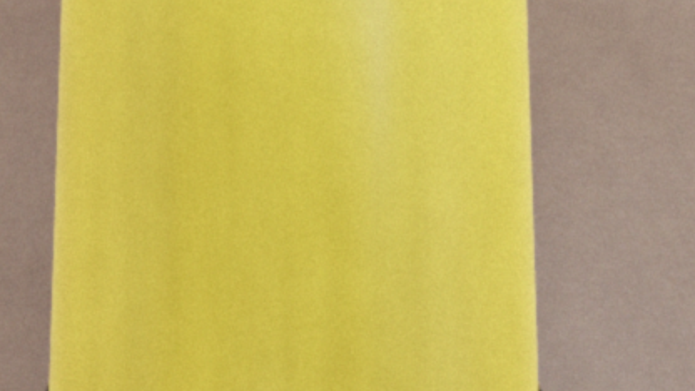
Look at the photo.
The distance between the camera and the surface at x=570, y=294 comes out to 229 millimeters.
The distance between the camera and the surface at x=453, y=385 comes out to 115 millimeters.
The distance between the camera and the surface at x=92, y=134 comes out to 122 millimeters.
